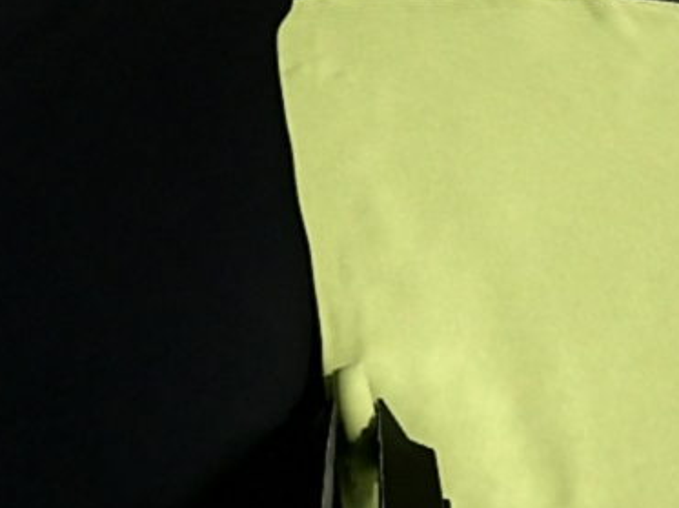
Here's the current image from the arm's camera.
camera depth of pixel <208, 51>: 25.1 centimetres.
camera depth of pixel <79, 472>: 15.7 centimetres.
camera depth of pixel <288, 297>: 18.5 centimetres.
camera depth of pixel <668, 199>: 19.8 centimetres.
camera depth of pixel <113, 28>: 27.0 centimetres.
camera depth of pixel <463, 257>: 18.7 centimetres.
